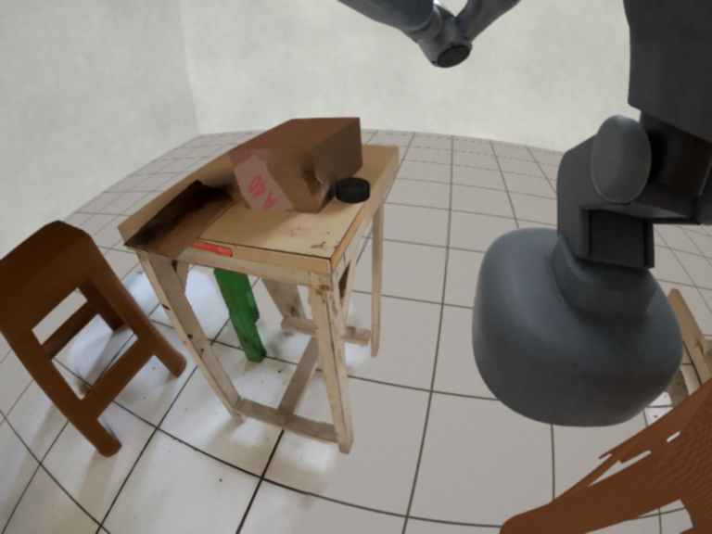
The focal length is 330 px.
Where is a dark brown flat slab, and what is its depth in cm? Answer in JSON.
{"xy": [201, 209], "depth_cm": 35.4}
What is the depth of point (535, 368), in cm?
52.8
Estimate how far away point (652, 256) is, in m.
0.508
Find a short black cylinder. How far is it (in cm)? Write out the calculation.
Pixel: (358, 193)
Edge pixels: (335, 190), (369, 190)
Span in pixels = 369 - 335 = 34 px
Physical span ≈ 3.9 cm
Distance = focal length * physical span / span in pixels = 330 * 3.9 / 34 = 37.9 cm
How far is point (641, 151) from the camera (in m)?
0.323
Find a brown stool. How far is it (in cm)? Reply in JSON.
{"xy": [46, 261], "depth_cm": 44.7}
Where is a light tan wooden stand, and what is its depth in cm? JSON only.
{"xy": [329, 270], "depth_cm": 30.3}
